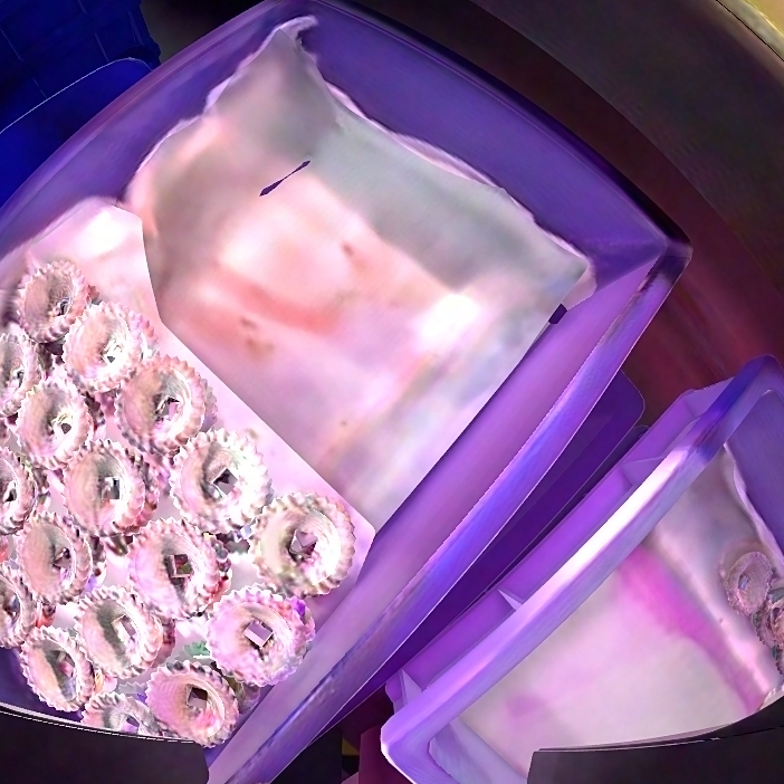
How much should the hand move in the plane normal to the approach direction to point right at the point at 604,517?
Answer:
6.9 inches to the right, then 0.9 inches down
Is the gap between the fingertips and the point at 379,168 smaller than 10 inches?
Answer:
no
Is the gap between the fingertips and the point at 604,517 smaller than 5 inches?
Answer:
no
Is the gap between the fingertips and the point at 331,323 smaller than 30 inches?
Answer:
yes
